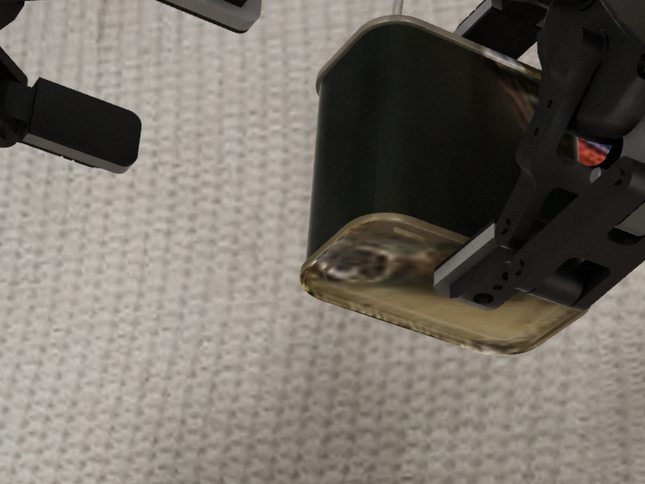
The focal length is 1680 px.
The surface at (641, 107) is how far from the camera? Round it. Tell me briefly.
Approximately 46cm.
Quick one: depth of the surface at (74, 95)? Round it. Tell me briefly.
Its depth is about 56cm.
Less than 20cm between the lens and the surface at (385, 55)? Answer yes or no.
no
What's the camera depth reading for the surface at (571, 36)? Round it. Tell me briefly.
It's about 48cm away.
